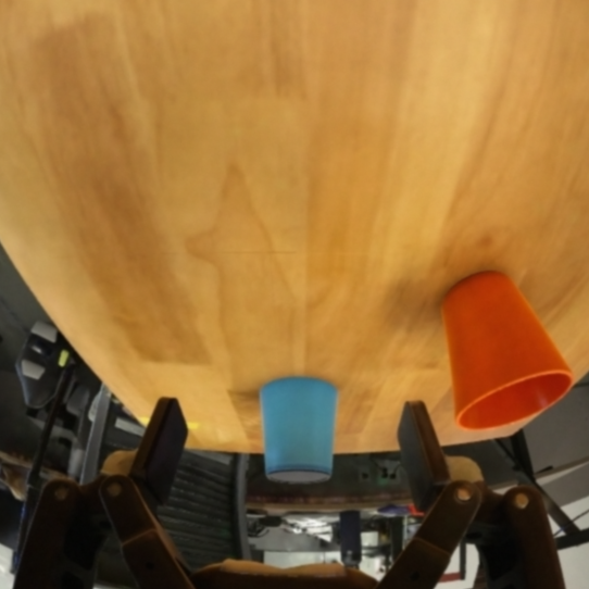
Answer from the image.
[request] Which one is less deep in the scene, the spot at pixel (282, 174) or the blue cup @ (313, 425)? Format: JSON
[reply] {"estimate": "spot at pixel (282, 174)"}
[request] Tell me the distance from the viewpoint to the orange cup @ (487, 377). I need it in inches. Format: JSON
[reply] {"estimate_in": 6.0}
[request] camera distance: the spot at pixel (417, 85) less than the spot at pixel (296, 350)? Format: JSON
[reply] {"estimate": true}
